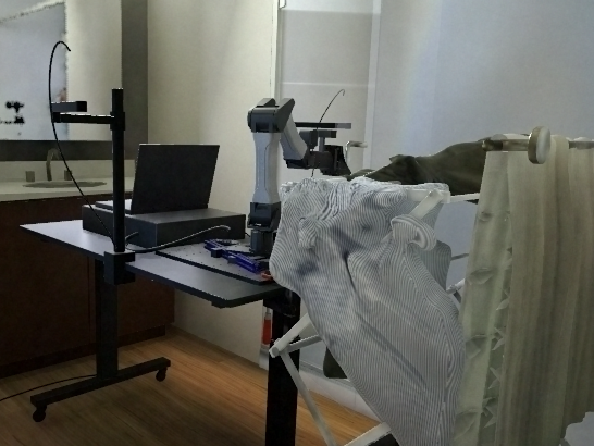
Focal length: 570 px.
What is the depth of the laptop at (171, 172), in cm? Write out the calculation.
Physical size ≈ 24.3 cm
Opposite edges: (171, 212), (172, 144)
Apparent size = √((172 - 171)² + (212 - 144)²) = 68 px
Distance = focal length · physical size / apparent size = 570 · 24.3 / 68 = 203.7 cm
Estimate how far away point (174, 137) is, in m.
3.138
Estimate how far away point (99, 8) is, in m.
3.002
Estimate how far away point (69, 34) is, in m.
2.913
